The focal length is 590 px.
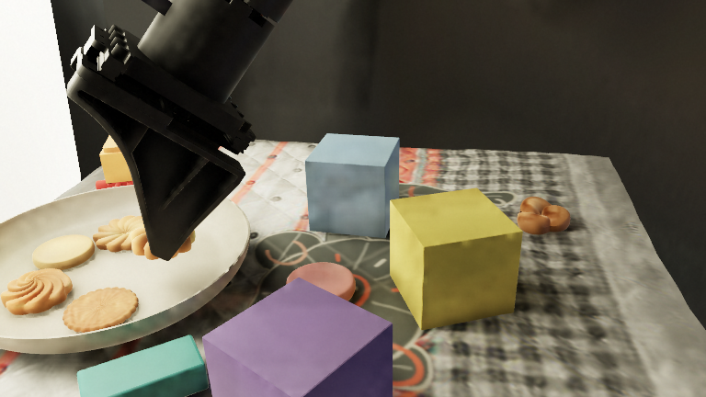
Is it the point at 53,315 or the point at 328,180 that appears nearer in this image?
the point at 53,315

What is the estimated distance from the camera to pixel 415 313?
0.35m

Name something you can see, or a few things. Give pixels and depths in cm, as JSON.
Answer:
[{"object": "swirl cookie", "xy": [31, 288], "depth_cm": 37.4}, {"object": "light blue cube", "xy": [356, 169], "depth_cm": 42.8}, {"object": "yellow cube", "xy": [476, 256], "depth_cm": 33.6}, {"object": "round cookie", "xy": [100, 315], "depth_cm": 36.1}]

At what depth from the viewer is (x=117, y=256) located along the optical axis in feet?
1.41

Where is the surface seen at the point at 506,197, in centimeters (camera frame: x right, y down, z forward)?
(13.2, -0.1, 50.7)

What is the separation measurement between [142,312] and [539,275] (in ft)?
0.85

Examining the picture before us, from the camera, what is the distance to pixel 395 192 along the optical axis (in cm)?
47.6

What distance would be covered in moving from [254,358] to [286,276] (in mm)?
164

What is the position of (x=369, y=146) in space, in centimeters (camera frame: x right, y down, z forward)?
(1.2, -4.0, 45.7)

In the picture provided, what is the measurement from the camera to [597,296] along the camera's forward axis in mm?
377

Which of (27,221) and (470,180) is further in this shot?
(470,180)

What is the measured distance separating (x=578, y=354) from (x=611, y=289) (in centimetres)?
7.3

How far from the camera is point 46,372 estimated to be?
33.0cm

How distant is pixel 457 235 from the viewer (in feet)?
1.10

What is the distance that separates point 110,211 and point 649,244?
0.41 metres

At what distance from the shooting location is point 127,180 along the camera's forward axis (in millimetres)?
514

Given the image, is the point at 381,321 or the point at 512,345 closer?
the point at 381,321

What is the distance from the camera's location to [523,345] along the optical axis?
1.108ft
